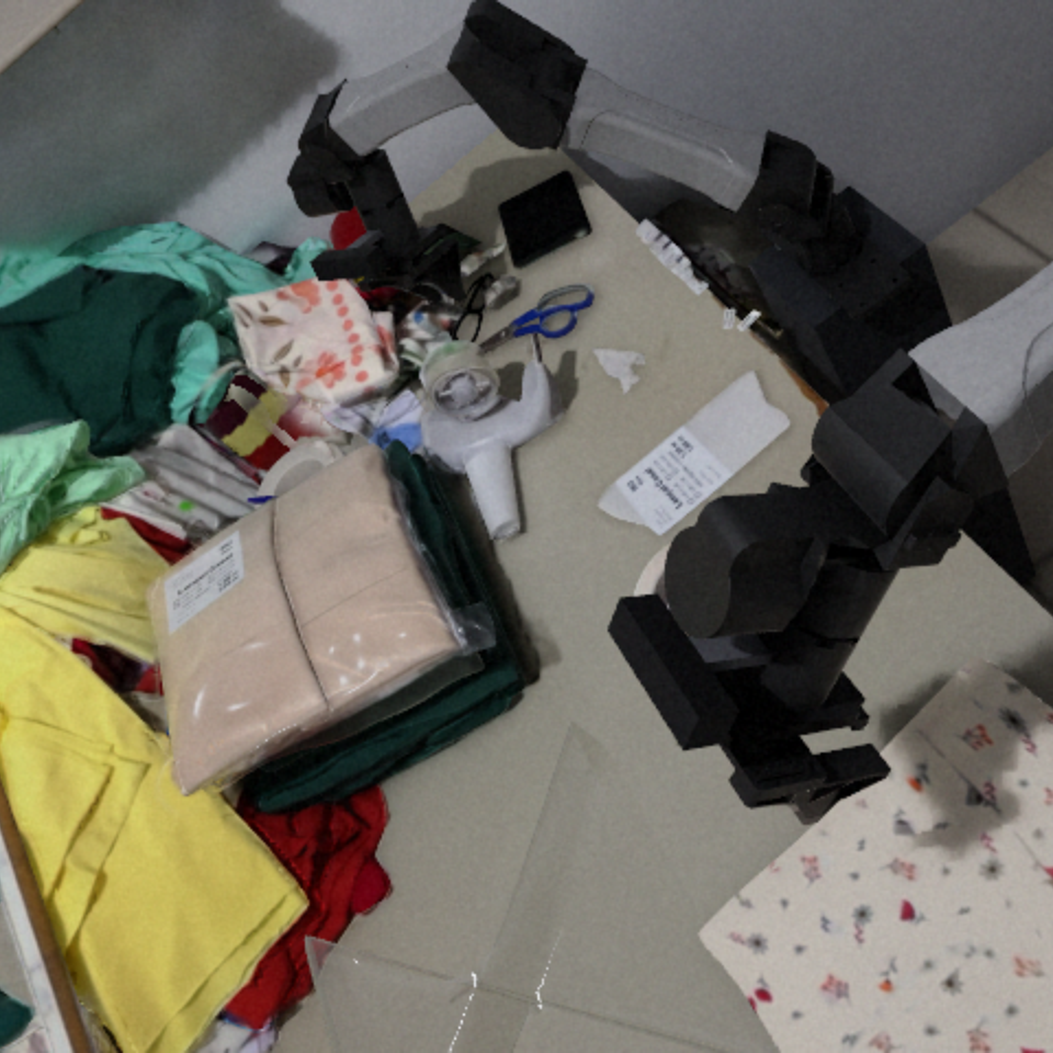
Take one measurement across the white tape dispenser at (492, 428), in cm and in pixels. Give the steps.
Actual size ≈ 20.7 cm
Edges: (486, 355), (502, 539)
Apparent size = sqrt((502 - 486)^2 + (539 - 355)^2) = 185 px
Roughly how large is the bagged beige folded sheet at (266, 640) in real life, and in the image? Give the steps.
Actual size ≈ 28.3 cm
Edges: (164, 695), (423, 557)
Apparent size = sqrt((423 - 164)^2 + (695 - 557)^2) = 293 px
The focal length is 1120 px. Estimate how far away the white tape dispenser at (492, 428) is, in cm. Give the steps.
Depth = focal length * actual size / apparent size = 1120 * 20.7 / 185 = 125.3 cm
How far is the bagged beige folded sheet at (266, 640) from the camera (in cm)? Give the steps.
Depth = focal length * actual size / apparent size = 1120 * 28.3 / 293 = 108.2 cm
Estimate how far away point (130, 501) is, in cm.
122.4
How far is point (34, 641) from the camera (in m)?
1.09
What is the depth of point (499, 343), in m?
1.40
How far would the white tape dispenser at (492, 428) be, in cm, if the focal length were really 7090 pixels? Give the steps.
Depth = focal length * actual size / apparent size = 7090 * 20.7 / 185 = 793.3 cm
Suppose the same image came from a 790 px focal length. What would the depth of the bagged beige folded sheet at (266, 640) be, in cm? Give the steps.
Depth = focal length * actual size / apparent size = 790 * 28.3 / 293 = 76.3 cm
